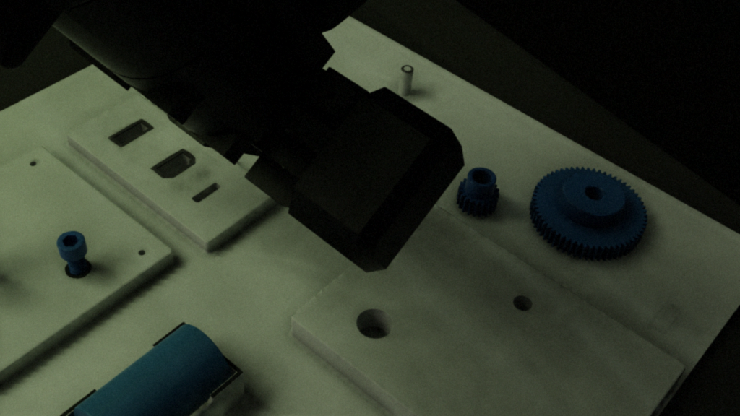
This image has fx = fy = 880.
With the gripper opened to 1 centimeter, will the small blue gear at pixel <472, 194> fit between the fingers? No.
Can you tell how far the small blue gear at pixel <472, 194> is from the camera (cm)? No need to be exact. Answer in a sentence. The small blue gear at pixel <472, 194> has a depth from the camera of 47 centimeters.
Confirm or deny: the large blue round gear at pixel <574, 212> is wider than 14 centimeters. No.
